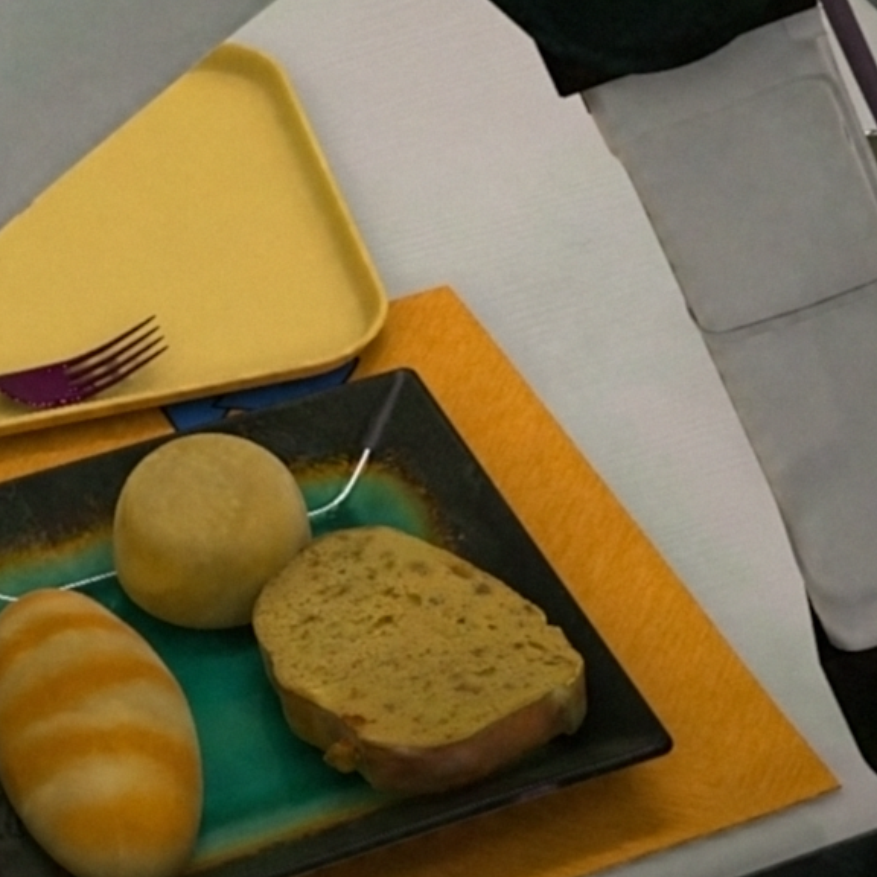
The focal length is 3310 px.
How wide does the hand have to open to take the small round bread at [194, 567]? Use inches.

2.3

